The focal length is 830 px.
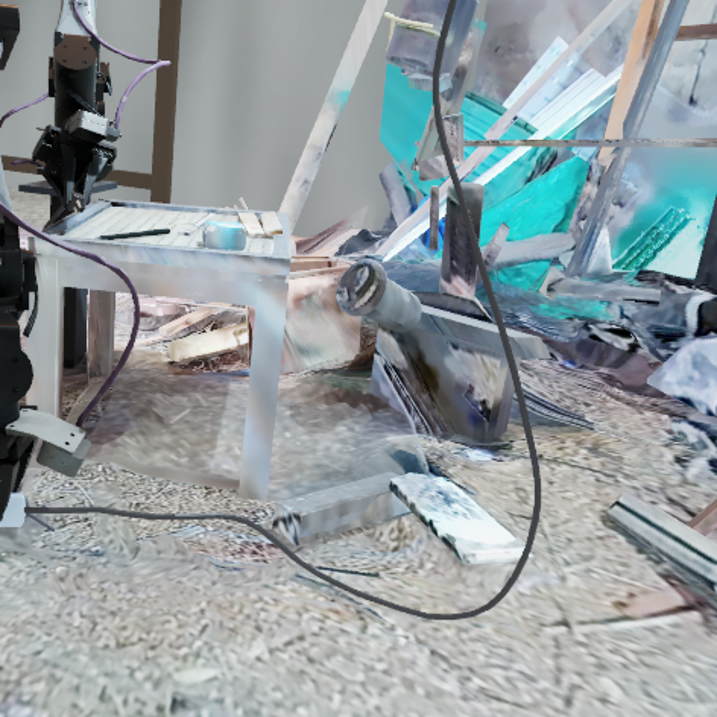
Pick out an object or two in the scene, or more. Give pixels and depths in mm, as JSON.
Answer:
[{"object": "grey block", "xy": [366, 492], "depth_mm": 1128}]

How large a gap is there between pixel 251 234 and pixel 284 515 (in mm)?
419

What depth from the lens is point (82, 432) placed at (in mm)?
793

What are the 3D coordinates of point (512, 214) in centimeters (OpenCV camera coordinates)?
(34.0, -32.4, 193.8)

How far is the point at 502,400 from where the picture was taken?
1.36 meters

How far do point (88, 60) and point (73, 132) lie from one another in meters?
0.11

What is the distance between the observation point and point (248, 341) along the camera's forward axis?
67.30 inches

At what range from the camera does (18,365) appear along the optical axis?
0.67 meters

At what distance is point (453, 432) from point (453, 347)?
0.464 ft

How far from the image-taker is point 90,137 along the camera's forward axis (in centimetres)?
107.7

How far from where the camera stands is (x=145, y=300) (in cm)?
195.1

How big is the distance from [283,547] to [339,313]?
0.76 meters

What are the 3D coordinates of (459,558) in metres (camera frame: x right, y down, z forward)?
(0.121, 0.244, 1.036)

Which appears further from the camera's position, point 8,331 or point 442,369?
point 442,369

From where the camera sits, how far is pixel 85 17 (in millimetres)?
1183

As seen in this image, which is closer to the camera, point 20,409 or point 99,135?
point 20,409

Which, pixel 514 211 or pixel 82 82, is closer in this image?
pixel 82 82

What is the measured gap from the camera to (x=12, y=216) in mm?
710
